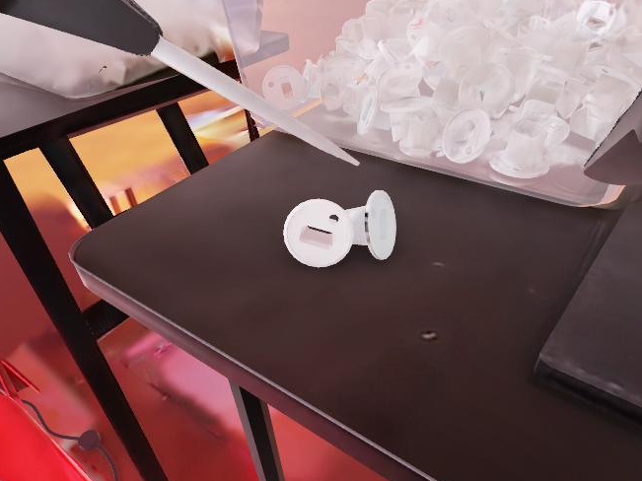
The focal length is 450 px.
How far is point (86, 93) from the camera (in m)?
0.439
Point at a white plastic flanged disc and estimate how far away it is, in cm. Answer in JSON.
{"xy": [330, 253], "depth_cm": 21.6}
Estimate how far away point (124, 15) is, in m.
0.097
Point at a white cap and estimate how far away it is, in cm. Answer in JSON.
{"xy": [377, 224], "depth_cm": 21.2}
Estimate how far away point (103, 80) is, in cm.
43.7
